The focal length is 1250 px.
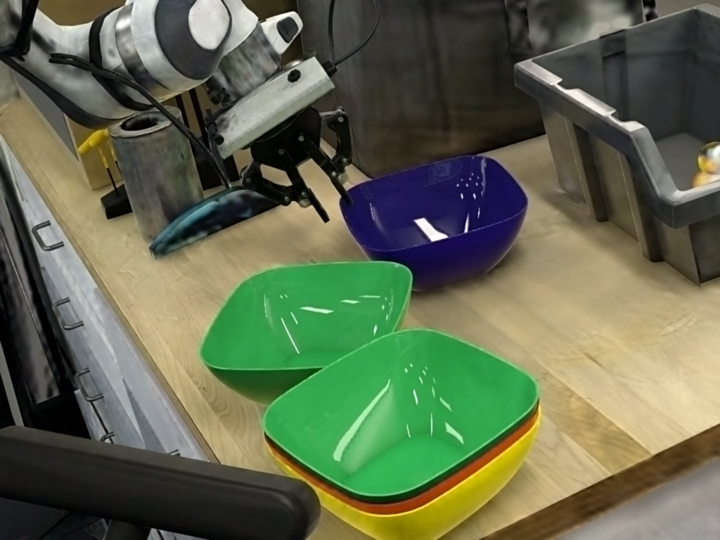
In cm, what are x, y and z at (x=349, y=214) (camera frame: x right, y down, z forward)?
(-1.3, -6.5, 146.0)

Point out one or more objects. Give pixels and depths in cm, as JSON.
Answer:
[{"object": "orange bowl", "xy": [459, 477], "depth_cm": 96.4}, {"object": "dark blue bowl", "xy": [477, 214], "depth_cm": 148.8}, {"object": "green bowl", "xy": [403, 437], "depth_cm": 113.1}, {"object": "yellow bowl", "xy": [459, 505], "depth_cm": 98.0}]

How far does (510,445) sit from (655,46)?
713mm

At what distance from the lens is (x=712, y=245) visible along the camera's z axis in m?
1.275

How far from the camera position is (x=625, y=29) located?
1504mm

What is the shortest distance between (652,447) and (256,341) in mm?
431

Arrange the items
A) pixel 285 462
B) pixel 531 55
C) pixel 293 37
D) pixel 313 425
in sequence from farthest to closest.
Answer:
pixel 531 55
pixel 293 37
pixel 313 425
pixel 285 462

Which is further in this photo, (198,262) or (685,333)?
(198,262)

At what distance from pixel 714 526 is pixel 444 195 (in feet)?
1.673

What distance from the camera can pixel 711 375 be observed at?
1.163 metres

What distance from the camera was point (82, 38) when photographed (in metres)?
1.185

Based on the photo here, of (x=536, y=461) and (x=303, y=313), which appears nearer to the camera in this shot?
(x=536, y=461)

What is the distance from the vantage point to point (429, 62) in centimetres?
157.0

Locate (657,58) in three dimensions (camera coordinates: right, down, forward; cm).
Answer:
(36.4, -25.9, 153.5)

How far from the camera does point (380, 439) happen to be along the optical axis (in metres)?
1.124

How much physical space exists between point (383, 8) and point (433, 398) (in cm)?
57.6

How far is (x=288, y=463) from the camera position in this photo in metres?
1.020

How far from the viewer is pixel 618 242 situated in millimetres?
1412
